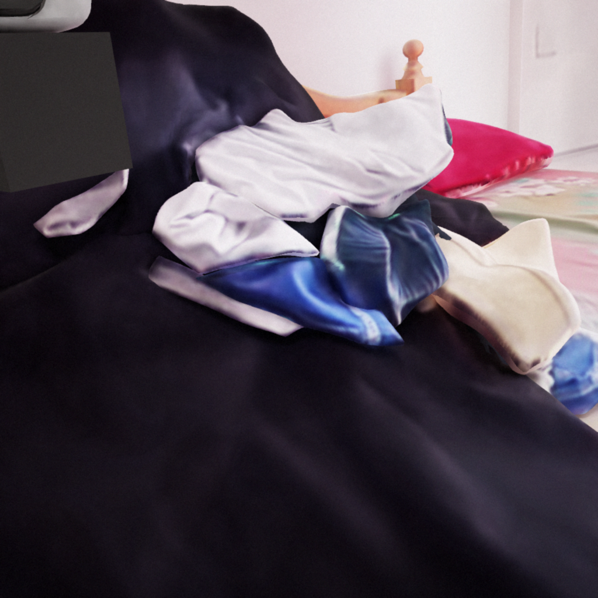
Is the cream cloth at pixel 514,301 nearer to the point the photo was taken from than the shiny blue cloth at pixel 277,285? No.
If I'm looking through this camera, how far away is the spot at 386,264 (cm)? 35.3
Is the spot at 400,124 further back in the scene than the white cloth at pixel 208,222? Yes.
